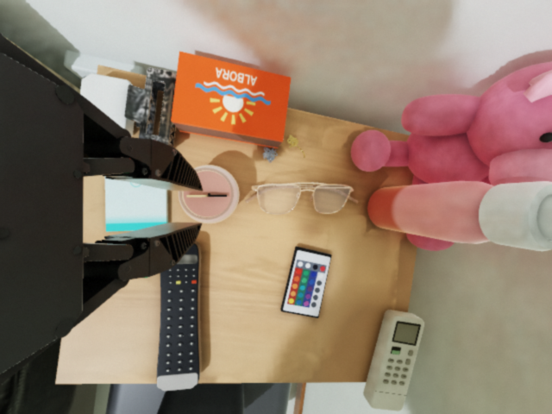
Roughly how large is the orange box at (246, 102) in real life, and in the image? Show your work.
Real size ≈ 12.6 cm
Edge pixels: (175, 90), (287, 110)
Size in the image = √((287 - 175)² + (110 - 90)²) = 114 px
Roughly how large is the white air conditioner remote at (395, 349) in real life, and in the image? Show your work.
Real size ≈ 14.3 cm
Edge pixels: (381, 409), (405, 312)
Size in the image = √((405 - 381)² + (409 - 312)²) = 100 px
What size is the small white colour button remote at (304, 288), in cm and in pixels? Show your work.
Real size ≈ 9.2 cm
Edge pixels: (299, 314), (313, 250)
Size in the image = √((313 - 299)² + (314 - 250)²) = 66 px
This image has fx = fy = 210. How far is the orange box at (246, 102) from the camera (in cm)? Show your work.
Distance = focal length × real size / size in the image = 210 × 12.6 / 114 = 23.2 cm
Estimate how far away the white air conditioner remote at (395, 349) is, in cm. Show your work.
Distance = focal length × real size / size in the image = 210 × 14.3 / 100 = 30.0 cm
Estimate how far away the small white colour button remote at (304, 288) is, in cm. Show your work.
Distance = focal length × real size / size in the image = 210 × 9.2 / 66 = 29.3 cm
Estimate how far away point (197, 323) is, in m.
0.266
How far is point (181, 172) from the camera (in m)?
0.148
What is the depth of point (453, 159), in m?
0.240
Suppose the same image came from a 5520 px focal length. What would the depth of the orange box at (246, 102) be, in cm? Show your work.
Distance = focal length × real size / size in the image = 5520 × 12.6 / 114 = 610.1 cm
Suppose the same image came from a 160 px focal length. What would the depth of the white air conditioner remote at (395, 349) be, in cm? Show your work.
Distance = focal length × real size / size in the image = 160 × 14.3 / 100 = 22.9 cm
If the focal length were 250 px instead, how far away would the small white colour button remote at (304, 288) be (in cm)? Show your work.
Distance = focal length × real size / size in the image = 250 × 9.2 / 66 = 34.8 cm
